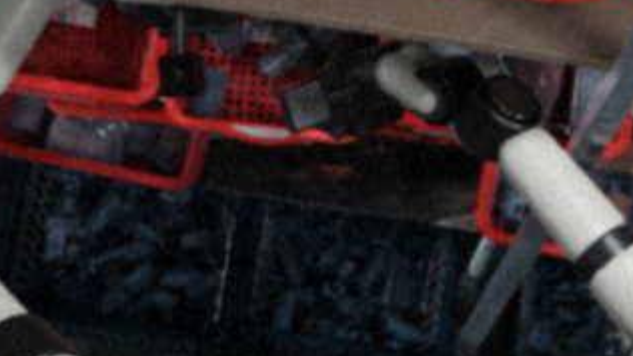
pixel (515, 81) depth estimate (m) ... 1.76
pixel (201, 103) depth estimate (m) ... 2.07
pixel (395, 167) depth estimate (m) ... 2.53
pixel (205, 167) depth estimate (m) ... 2.52
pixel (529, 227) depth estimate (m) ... 2.18
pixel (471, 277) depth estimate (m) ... 2.81
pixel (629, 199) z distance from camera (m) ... 2.47
